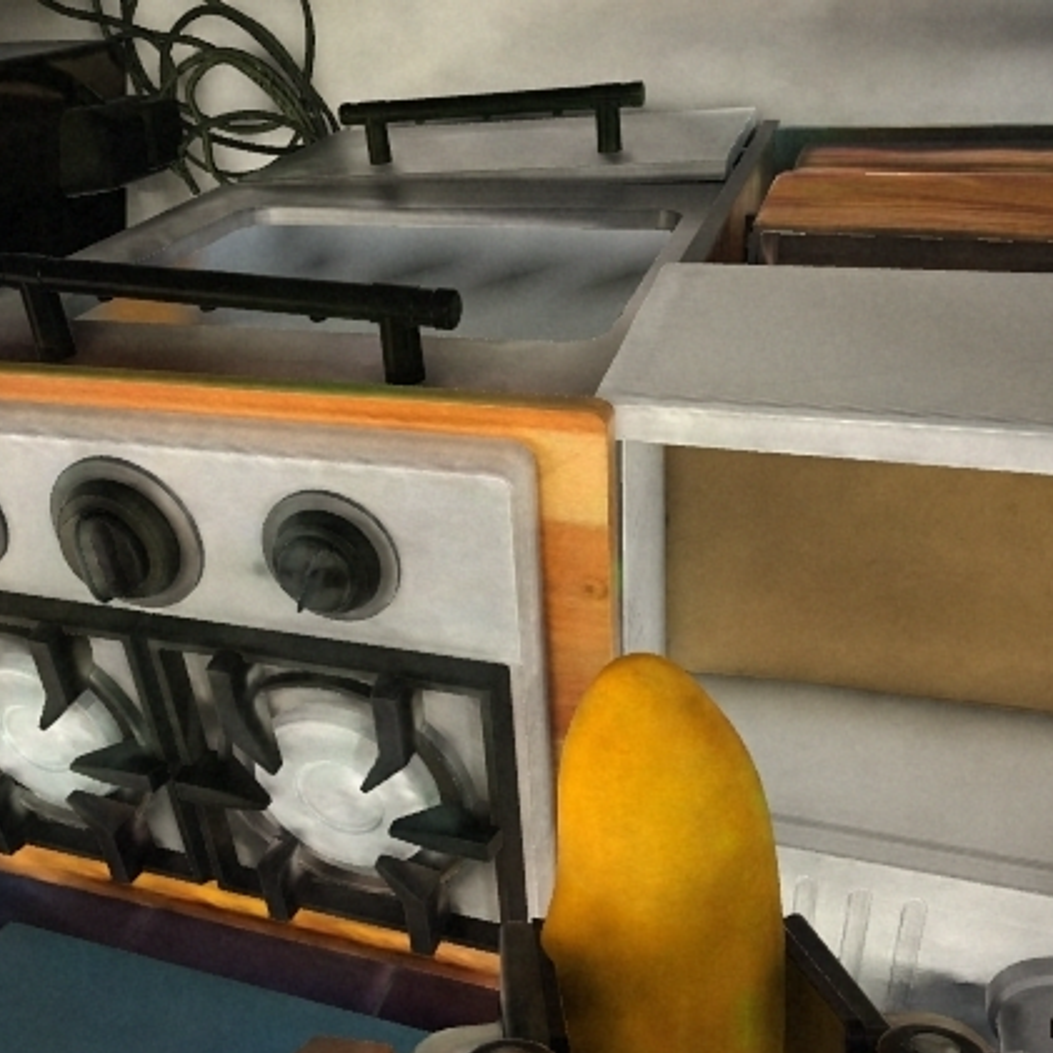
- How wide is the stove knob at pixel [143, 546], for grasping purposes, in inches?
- Approximately 1.8 inches
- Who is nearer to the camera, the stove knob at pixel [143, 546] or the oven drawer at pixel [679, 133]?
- The stove knob
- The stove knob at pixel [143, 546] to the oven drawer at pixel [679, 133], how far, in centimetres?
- Approximately 49.1 centimetres
